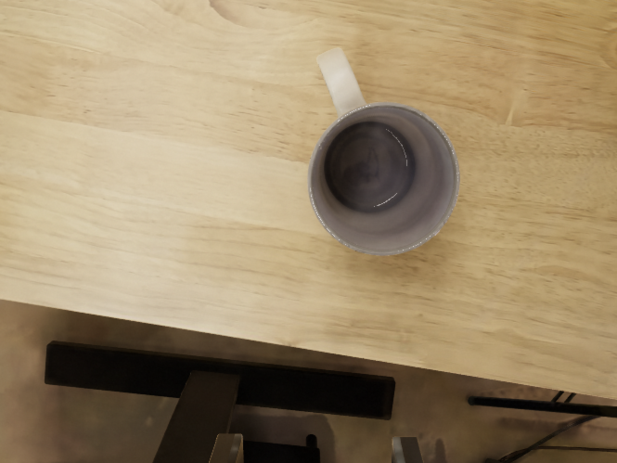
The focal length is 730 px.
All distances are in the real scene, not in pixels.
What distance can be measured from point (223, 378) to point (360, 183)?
72.2cm

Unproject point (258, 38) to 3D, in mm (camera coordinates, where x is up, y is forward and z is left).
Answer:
(136, 511, 35)

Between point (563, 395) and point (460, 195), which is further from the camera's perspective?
point (563, 395)

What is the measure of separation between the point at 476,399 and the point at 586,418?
20.3cm

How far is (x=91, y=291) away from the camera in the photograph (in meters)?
0.54

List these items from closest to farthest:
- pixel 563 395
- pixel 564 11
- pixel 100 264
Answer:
pixel 564 11
pixel 100 264
pixel 563 395

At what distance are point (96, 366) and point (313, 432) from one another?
0.39m

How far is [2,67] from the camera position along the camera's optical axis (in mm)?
517

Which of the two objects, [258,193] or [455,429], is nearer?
[258,193]

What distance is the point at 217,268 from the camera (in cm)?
53.7

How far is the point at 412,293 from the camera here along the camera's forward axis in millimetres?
537

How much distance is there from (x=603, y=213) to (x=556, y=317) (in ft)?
0.28

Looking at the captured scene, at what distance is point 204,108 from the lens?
0.52m

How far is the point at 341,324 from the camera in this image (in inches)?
21.33

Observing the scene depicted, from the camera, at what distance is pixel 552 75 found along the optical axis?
0.51 metres

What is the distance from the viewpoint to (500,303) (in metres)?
0.54

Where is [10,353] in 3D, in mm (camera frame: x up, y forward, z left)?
(-209, 1258, 511)
